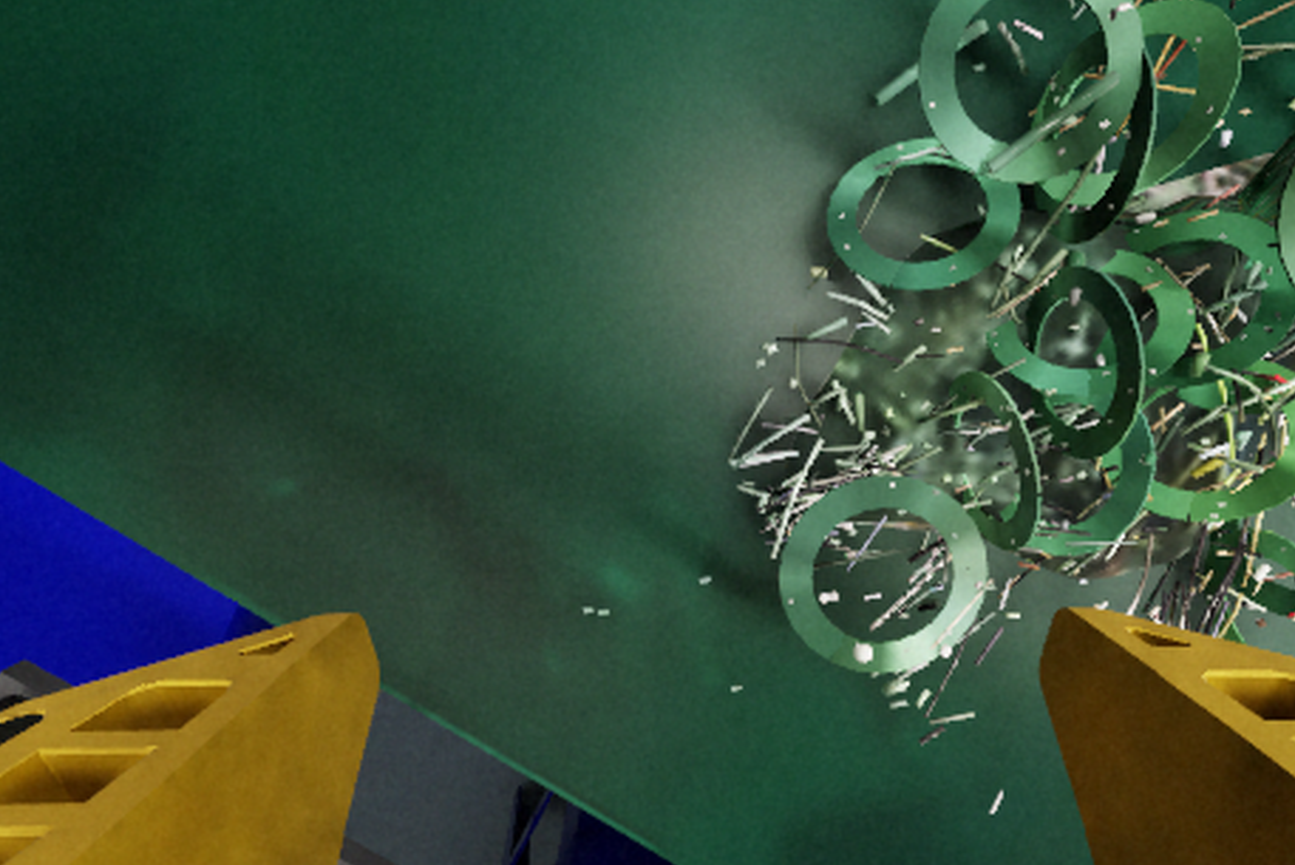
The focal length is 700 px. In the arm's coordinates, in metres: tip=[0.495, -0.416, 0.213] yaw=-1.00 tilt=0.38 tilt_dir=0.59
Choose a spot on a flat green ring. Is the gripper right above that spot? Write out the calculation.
Flat green ring: pixel (797, 588)
Spot straight below the gripper: (695, 432)
Gap right in the picture ≈ 0.033 m
Gap up in the picture ≈ -0.041 m
Picture right, in the arm's axes = (cos(yaw), sin(yaw)) = (cos(-1.00), sin(-1.00)) = (0.540, -0.841)
Picture up, in the arm's axes = (-sin(yaw), cos(yaw)) = (0.841, 0.540)
Move = gap right × picture right + gap up × picture up = 0.033 × (0.540, -0.841) + (-0.041) × (0.841, 0.540) = (-0.017, -0.050) m
New position = tip + move = (0.495, -0.416) + (-0.017, -0.050) = (0.478, -0.466) m
Length of the move = √((-0.017)² + (-0.050)²) = 0.053 m
Lined up (within 0.02 m)? 0.053 ≥ 0.02, so no
